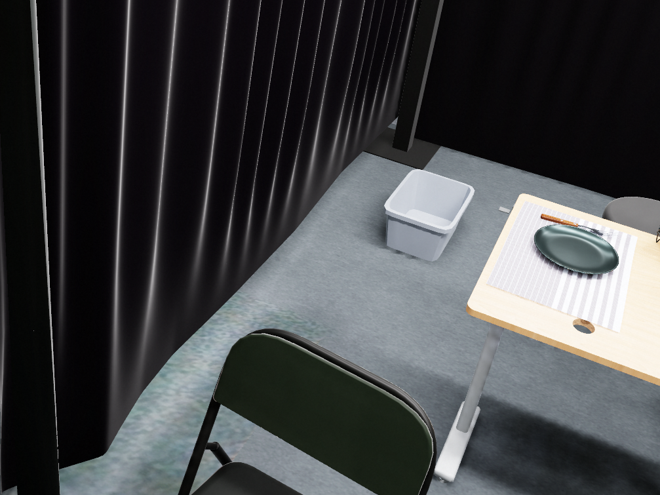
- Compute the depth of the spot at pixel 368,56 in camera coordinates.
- 9.6 ft
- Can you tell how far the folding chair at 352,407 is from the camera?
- 4.3 ft
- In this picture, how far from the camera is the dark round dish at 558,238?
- 6.4 ft
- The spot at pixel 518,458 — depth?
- 7.2 ft
